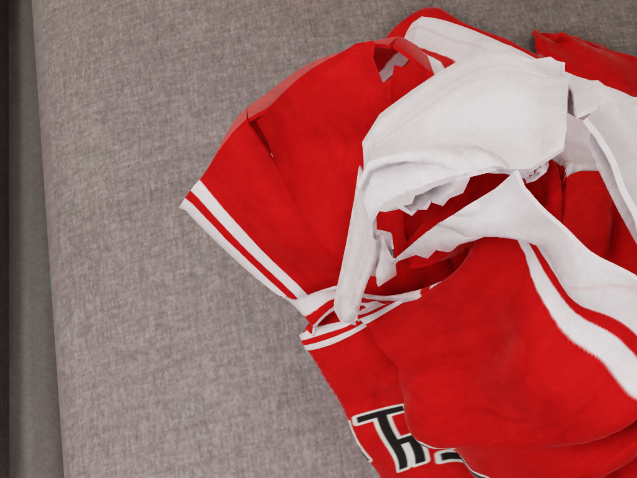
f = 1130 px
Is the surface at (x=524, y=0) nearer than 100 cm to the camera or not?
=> Yep
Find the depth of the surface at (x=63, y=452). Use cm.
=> It's roughly 67.5 cm from the lens.
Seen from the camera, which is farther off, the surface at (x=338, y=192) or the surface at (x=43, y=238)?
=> The surface at (x=43, y=238), I'd say.
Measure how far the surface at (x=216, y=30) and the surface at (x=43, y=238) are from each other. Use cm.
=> ~26.3 cm
